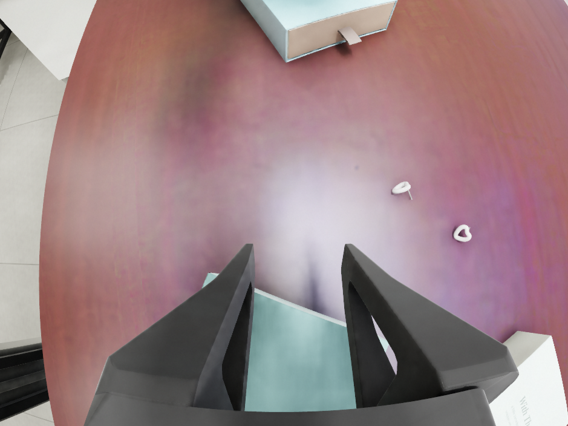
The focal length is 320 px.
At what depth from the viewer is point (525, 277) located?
0.178m

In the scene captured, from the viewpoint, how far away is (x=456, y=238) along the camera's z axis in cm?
18.1

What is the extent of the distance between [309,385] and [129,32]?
28.9 cm

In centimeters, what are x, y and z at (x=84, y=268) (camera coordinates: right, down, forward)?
(-13.0, 3.6, 17.8)

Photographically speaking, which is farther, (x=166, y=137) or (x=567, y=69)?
(x=567, y=69)

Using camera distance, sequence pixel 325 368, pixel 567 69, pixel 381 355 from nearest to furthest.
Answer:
pixel 381 355
pixel 325 368
pixel 567 69

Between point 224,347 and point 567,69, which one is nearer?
point 224,347

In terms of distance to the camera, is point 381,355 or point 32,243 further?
point 32,243

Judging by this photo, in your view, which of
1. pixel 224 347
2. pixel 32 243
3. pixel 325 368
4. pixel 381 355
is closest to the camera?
pixel 224 347

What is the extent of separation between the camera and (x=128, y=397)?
1.64 inches

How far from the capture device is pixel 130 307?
17.4 cm

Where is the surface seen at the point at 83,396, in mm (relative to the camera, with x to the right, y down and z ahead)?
(-135, 123, 159)

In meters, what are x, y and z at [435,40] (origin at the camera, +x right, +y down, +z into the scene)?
(0.128, -0.145, 0.219)

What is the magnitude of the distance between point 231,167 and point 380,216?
0.095 metres

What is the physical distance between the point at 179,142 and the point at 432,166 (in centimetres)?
16.7

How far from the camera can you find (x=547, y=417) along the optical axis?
123mm

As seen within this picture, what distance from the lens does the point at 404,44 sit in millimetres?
216

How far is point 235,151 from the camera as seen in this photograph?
195 mm

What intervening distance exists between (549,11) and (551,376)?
1.350 ft

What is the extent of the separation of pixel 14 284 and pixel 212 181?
4.022 feet

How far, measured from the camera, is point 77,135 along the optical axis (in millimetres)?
198

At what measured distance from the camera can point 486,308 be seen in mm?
174

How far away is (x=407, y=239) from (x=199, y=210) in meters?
0.127
